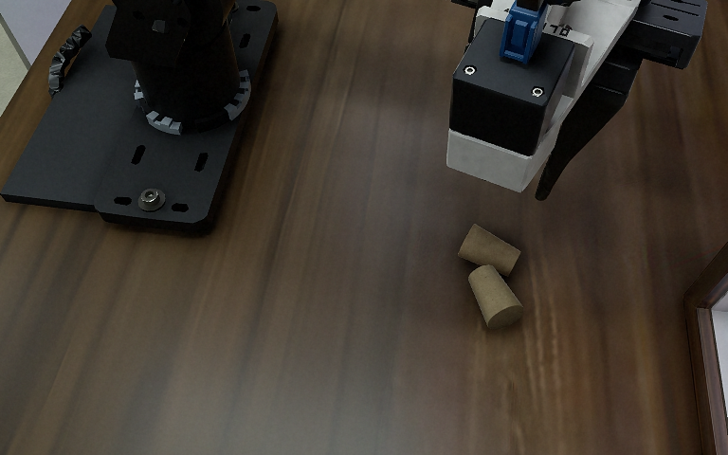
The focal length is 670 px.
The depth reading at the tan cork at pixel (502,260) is 369 millimeters.
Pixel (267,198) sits 413 millimeters from the camera.
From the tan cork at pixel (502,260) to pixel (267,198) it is 148 millimeters.
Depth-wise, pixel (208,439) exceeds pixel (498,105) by 133 millimeters.
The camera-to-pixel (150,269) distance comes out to 386 millimeters.
